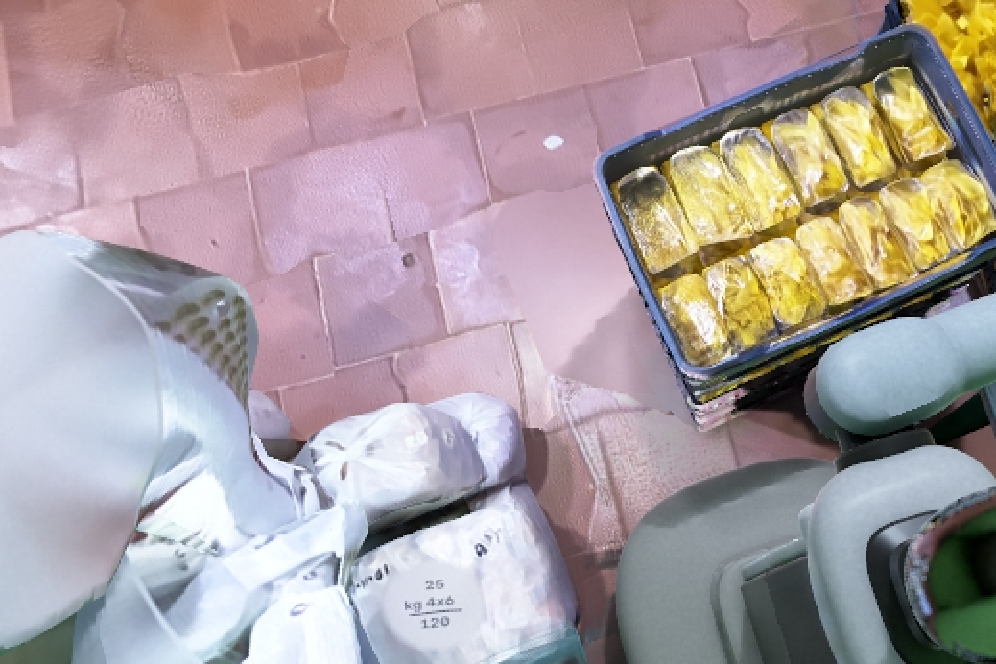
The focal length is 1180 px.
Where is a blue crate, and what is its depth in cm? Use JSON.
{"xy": [933, 77], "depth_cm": 194.7}
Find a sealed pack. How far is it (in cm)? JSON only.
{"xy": [839, 118], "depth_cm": 195.7}
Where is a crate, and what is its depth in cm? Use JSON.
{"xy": [770, 388], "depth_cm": 230.0}
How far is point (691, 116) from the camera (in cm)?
191.5
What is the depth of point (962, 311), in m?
1.236
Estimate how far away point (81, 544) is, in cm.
193.5
